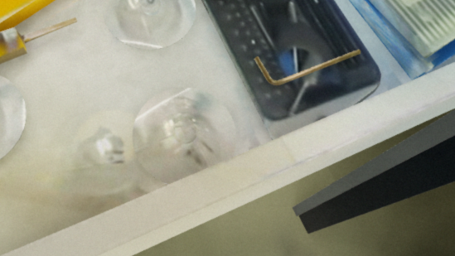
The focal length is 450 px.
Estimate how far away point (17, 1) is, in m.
0.228
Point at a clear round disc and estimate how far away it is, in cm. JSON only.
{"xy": [142, 15], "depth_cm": 23.5}
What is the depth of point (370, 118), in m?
0.193
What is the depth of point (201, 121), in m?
0.215
